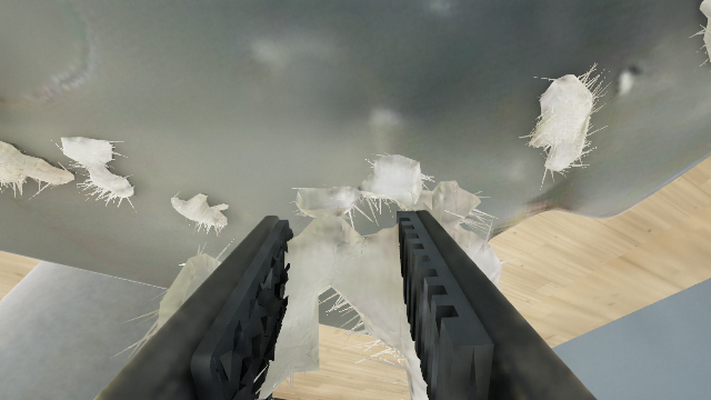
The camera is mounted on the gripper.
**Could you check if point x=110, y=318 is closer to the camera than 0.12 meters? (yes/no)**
no

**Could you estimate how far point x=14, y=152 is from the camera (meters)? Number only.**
0.106

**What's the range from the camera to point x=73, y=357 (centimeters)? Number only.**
25.0

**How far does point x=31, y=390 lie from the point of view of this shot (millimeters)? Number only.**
225

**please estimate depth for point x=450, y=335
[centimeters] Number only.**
3.0

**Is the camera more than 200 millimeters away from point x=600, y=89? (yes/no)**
no

